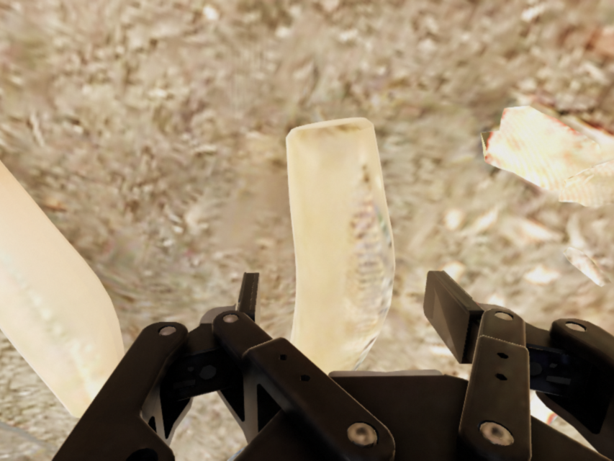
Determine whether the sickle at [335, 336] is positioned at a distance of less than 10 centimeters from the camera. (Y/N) N
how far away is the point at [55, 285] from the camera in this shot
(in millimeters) Roughly 147 millimeters.
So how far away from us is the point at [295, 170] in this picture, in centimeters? Roughly 14.6 centimeters from the viewpoint.
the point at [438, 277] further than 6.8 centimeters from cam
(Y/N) Y
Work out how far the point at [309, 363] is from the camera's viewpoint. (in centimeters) Somewhere near 8.7 centimeters.
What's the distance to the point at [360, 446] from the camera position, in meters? 0.065 meters from the camera.
